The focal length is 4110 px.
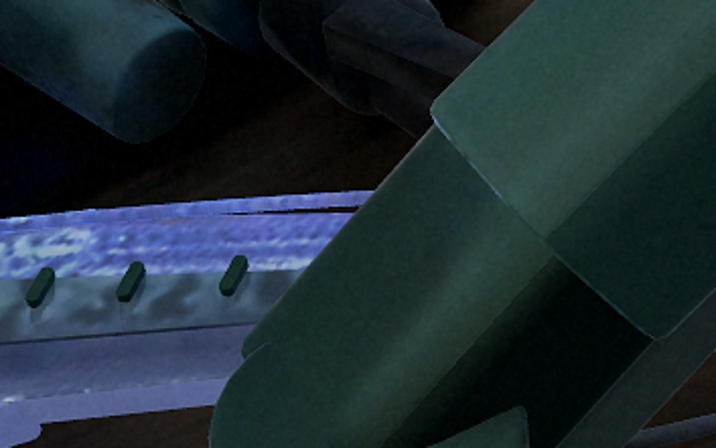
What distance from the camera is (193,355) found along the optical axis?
26.73 inches

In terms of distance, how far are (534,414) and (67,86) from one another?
20.1 centimetres

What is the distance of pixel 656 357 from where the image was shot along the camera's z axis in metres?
0.584

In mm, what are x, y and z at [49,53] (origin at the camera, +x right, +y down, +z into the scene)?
(-56, -31, 748)

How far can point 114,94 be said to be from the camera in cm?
74.0

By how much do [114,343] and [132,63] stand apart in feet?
0.235

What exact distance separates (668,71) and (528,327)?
4.1 centimetres

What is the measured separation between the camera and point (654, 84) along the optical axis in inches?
21.46

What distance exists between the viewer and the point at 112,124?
29.31 inches

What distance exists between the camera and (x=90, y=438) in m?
0.719

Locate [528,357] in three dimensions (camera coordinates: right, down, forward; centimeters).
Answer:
(2.3, 1.8, 56.2)

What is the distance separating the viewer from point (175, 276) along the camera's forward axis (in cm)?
68.8

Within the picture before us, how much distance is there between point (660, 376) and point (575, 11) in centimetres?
6.0

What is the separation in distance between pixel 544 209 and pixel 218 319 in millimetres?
141

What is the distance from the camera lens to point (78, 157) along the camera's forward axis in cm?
76.1

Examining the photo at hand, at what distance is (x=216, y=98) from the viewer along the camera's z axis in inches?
30.11

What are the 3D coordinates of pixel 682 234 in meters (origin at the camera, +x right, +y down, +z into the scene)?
(0.044, 0.001, 0.555)

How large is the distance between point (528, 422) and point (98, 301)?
5.43 inches
